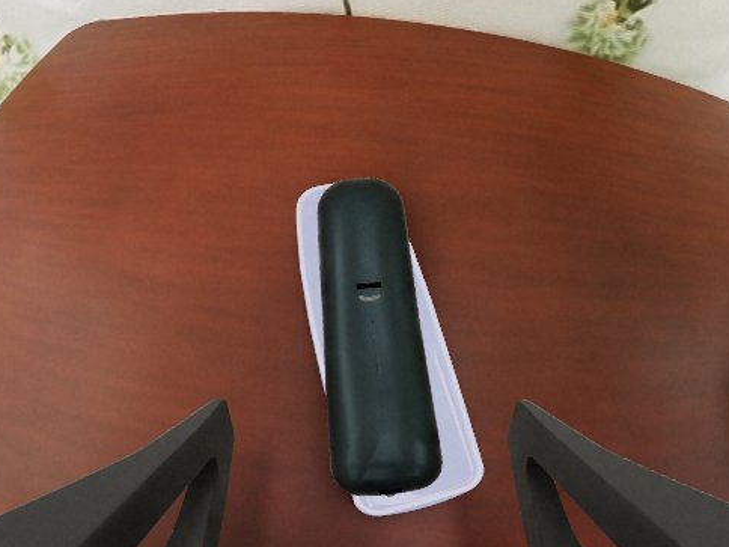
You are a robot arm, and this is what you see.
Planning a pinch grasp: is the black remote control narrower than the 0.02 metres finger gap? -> No.
